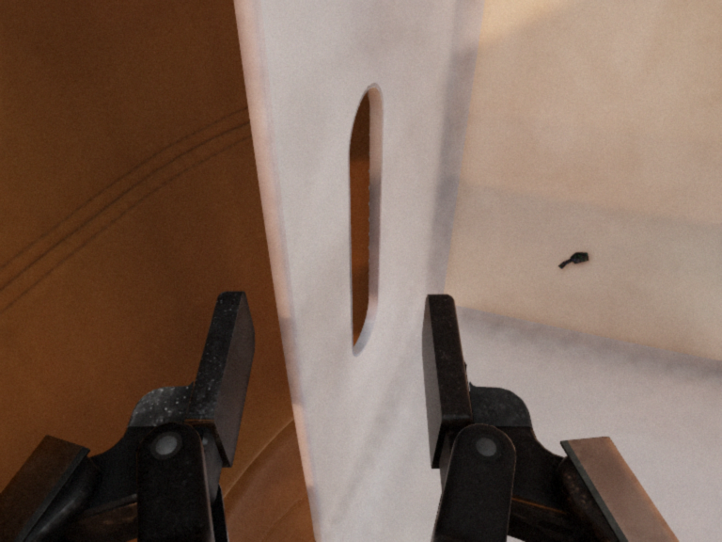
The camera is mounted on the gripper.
Is the surface at (179, 315) positioned less than 13 centimetres from the arm's fingertips?
1. No
2. Yes
2.
Is the surface at (117, 132) positioned less than 5 centimetres from the arm's fingertips?
1. No
2. Yes
1.
Is the surface at (386, 32) positioned less than 5 centimetres from the arm's fingertips?
1. Yes
2. No
2.
